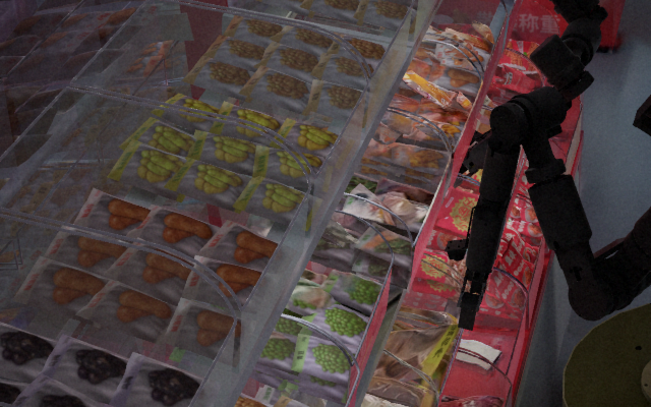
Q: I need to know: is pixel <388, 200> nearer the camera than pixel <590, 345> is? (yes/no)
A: Yes
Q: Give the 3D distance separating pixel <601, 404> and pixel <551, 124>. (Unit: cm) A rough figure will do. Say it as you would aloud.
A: Seventy-three centimetres
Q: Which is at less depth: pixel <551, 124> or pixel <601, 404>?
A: Pixel <551, 124>
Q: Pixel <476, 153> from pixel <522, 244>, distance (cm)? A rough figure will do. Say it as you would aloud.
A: Thirty-seven centimetres
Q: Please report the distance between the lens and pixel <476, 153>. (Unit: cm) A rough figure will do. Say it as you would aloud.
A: Two hundred forty-three centimetres
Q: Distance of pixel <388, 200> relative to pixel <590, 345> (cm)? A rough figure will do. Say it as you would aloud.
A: Seventy-five centimetres
